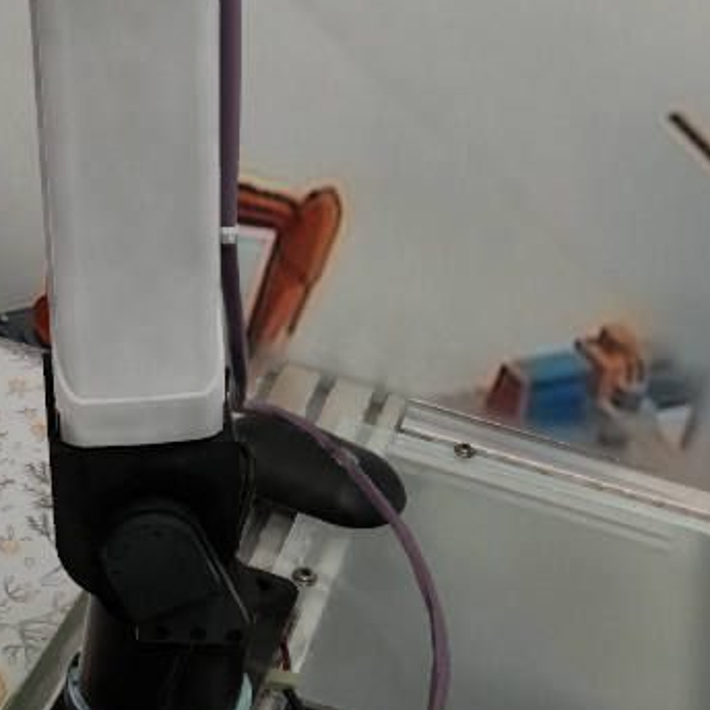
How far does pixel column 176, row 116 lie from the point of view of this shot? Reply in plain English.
It's 491 millimetres away.

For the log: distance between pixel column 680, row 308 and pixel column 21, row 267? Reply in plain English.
About 365 millimetres, straight-line.

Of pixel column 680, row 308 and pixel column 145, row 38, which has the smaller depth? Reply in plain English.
That would be pixel column 145, row 38.

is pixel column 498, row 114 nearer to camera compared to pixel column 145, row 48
no

